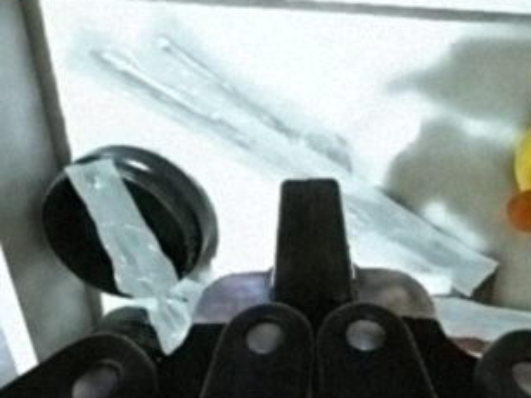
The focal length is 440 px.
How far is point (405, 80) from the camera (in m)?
0.221
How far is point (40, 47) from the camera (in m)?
0.242
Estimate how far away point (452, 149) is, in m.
0.233
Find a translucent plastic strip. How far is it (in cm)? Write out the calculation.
Pixel: (260, 154)
Edge pixels: (65, 39), (483, 280)
Size in the image = √((483 − 65)² + (280 − 39)²) = 482 px
Real size ≈ 26.5 cm
Distance = focal length × real size / size in the image = 440 × 26.5 / 482 = 24.2 cm
